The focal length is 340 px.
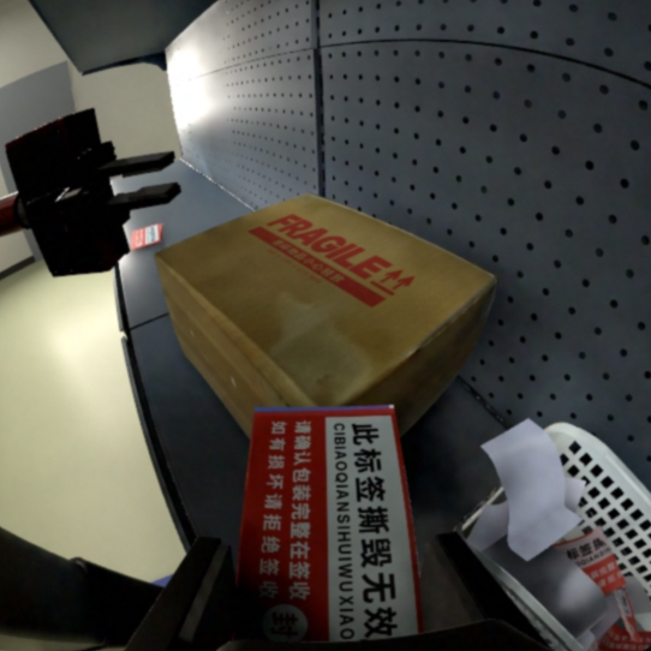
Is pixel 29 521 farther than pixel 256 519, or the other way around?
pixel 29 521

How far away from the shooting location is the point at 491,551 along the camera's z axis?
166 mm

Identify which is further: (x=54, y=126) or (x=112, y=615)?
(x=112, y=615)

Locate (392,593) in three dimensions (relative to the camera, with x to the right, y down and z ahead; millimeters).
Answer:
(20, 76, 73)

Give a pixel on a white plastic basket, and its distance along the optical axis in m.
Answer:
[634,488], 0.133 m

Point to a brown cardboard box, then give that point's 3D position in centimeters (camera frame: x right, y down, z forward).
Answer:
(350, 302), at (1.4, -1.4, 19.6)

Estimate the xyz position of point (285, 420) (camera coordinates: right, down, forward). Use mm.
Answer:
(-15, 36, 122)

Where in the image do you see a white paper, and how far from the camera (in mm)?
(521,445), 181 mm

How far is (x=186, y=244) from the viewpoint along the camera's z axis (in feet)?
0.85

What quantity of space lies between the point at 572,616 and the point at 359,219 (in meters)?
0.34

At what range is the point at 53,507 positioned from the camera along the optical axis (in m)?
1.01

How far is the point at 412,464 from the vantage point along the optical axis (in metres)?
0.25

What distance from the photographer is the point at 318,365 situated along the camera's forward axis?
0.16 m

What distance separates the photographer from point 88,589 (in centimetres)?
31.3

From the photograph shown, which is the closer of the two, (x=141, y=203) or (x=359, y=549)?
(x=359, y=549)

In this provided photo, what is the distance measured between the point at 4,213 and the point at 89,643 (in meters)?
0.56

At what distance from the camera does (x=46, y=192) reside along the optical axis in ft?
0.67

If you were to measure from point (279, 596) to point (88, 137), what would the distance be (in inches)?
12.93

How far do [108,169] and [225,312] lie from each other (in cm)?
16.4

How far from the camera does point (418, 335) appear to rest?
0.17 meters
